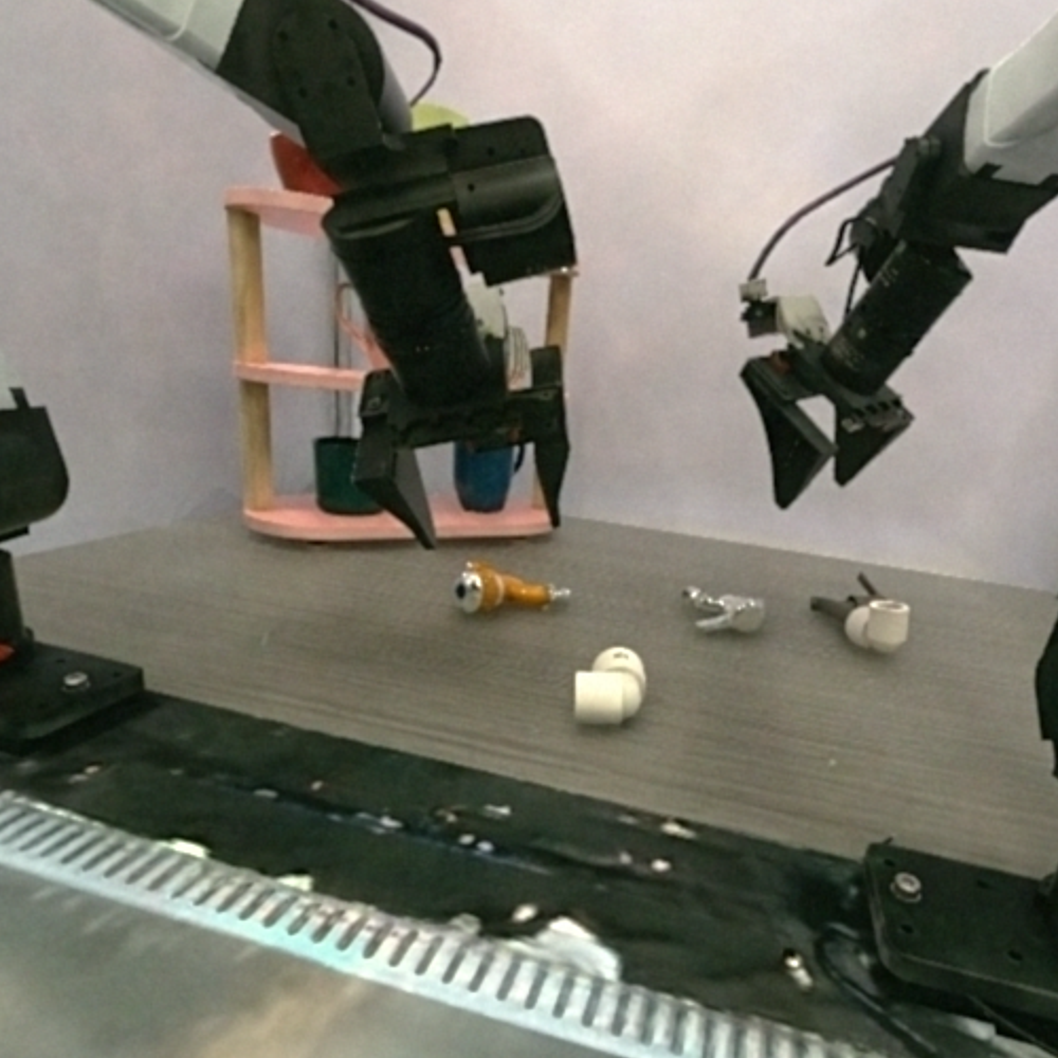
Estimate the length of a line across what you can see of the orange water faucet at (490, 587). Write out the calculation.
True size ≈ 9.6 cm
Endpoints: (452, 587), (553, 587)
Size in the image = 553 - 452 = 101 px
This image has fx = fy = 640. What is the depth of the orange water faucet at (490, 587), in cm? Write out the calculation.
Distance = focal length * true size / size in the image = 640 * 9.6 / 101 = 60.8 cm
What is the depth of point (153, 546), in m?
0.679
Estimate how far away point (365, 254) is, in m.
0.312
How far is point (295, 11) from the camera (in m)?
0.280
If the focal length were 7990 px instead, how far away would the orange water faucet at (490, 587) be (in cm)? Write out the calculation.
Distance = focal length * true size / size in the image = 7990 * 9.6 / 101 = 759.4 cm
